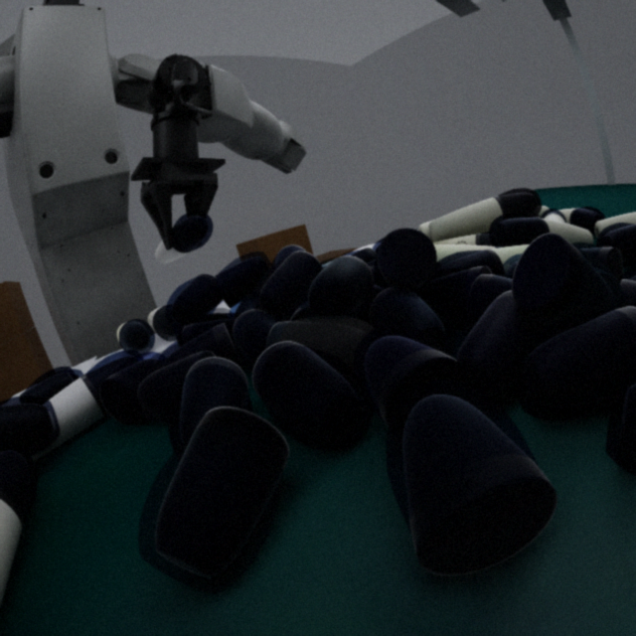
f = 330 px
Prompt: What is the distance between the camera and point (73, 136)?
(A) 594 millimetres
(B) 364 millimetres
Response: B

Prompt: How far away from the viewer does point (205, 122) sit?
(A) 375 millimetres
(B) 1069 millimetres
(C) 1805 millimetres
(D) 633 millimetres
Response: A

Prompt: Give the 3D distance separating point (613, 465) and point (420, 512).
(A) 132 millimetres
(B) 224 millimetres
(C) 45 millimetres
(D) 77 millimetres
Response: D

Prompt: the depth at point (406, 380)?
(A) 108 millimetres
(B) 187 millimetres
(C) 323 millimetres
(D) 63 millimetres
Response: A

Prompt: need distance point (406, 380) to point (73, 136)
(A) 275 millimetres
(B) 2701 millimetres
(C) 589 millimetres
(D) 1262 millimetres
Response: C

Prompt: Give the depth of point (613, 465) relative to the camera.
(A) 37 millimetres
(B) 69 millimetres
Response: B

Prompt: How far would I have to move to get from point (324, 629) to point (205, 122) in a straight line?
(A) 498 millimetres
(B) 58 millimetres
(C) 119 millimetres
(D) 244 millimetres
Response: A

Prompt: Find the distance between point (324, 629) and the camera.
(A) 58 millimetres
(B) 98 millimetres
Response: A

